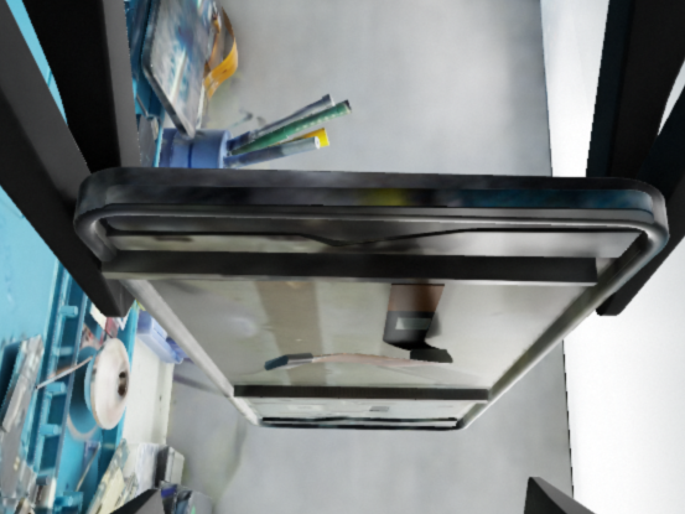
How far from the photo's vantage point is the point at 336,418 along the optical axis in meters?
0.222

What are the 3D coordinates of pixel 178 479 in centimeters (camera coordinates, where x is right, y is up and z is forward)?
(-11.7, -16.0, 45.8)

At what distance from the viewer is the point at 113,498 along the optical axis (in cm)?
33.8

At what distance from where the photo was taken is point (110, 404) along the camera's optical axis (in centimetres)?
33.2

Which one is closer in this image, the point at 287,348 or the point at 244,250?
the point at 244,250

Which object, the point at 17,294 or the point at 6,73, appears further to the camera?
the point at 17,294

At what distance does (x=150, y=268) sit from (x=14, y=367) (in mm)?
210

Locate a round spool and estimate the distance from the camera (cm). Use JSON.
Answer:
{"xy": [108, 364], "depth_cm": 33.2}

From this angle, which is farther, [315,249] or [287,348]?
[287,348]

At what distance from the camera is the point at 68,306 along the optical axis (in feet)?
1.059

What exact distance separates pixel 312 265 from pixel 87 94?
4.4 centimetres

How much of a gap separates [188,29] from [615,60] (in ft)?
1.358

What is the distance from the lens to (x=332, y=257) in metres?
0.093

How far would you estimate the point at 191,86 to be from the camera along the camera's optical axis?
470 millimetres

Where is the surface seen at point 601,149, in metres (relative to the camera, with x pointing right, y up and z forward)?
(0.042, 0.017, 0.108)

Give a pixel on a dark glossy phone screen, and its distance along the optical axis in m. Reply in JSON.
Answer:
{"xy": [177, 39], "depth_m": 0.451}

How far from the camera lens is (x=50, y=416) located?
307 millimetres

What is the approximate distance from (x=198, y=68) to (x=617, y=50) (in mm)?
420

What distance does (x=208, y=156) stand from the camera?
0.460 metres
